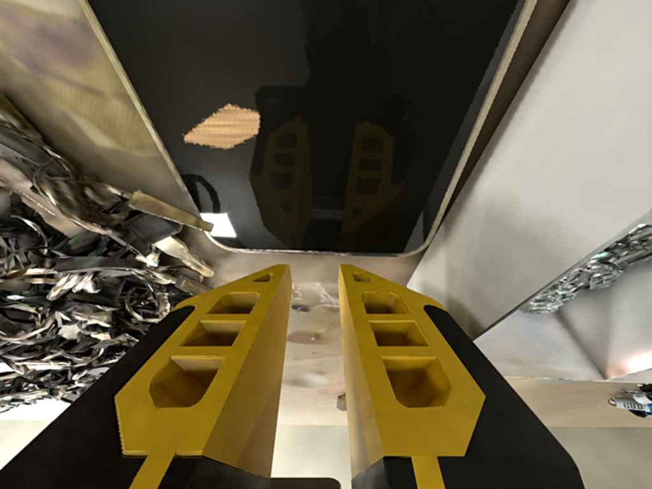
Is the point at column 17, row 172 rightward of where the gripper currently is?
no

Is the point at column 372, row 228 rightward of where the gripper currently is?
yes

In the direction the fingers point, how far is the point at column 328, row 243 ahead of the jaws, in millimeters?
7 mm.

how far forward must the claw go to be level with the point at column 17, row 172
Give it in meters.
I'd say 0.011 m.

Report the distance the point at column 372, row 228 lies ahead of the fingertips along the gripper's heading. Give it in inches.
Roughly 0.2 in ahead of the tips.

